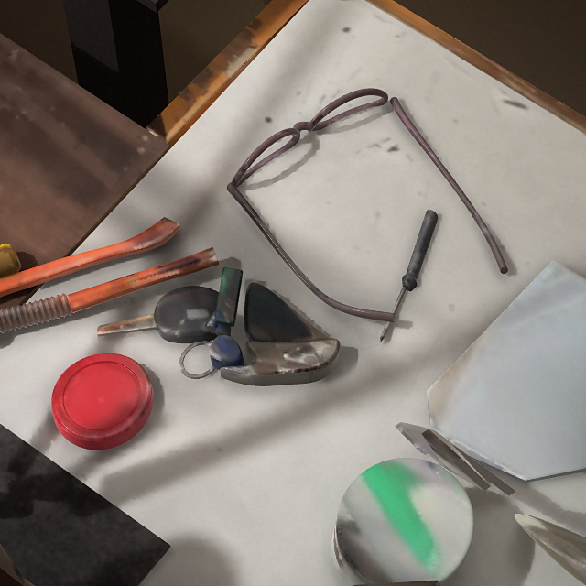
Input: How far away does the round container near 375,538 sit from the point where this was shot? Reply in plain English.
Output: The round container near 375,538 sits about 3.7 feet away.
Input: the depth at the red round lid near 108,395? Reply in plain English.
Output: It's about 4.0 feet away.
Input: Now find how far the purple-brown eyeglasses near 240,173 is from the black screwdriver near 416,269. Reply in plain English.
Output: About 0.5 feet apart.
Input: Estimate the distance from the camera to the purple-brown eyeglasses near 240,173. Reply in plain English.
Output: The camera is 4.2 feet from the purple-brown eyeglasses near 240,173.
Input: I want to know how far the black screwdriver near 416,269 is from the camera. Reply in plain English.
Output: Somewhere near 4.1 feet.
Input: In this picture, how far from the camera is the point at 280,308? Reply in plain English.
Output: Around 4.1 feet.
